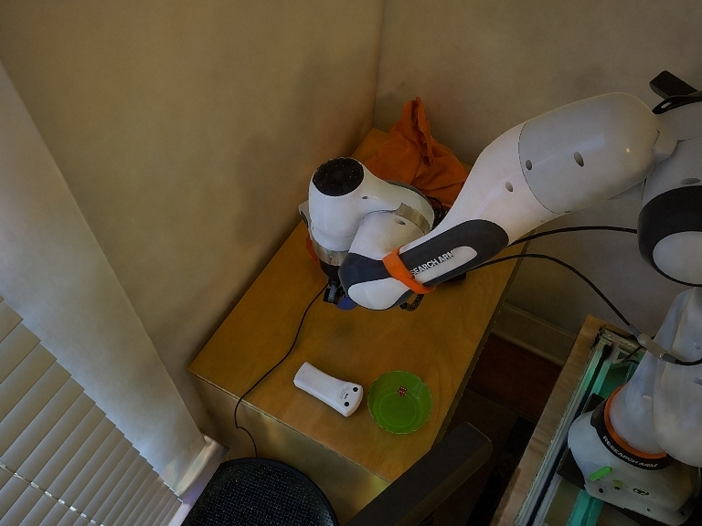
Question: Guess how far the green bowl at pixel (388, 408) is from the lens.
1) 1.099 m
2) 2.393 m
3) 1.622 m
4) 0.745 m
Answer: 1) 1.099 m

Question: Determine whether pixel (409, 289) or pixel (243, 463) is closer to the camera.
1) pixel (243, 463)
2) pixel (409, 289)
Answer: 2) pixel (409, 289)

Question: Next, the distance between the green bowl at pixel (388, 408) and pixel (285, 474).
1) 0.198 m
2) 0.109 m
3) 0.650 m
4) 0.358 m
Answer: 4) 0.358 m

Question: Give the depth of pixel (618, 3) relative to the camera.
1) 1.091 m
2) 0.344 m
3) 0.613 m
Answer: 1) 1.091 m

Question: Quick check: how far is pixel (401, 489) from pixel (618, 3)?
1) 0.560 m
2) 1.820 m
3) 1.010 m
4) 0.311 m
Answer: 3) 1.010 m

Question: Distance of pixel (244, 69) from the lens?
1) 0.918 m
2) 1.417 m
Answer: 1) 0.918 m

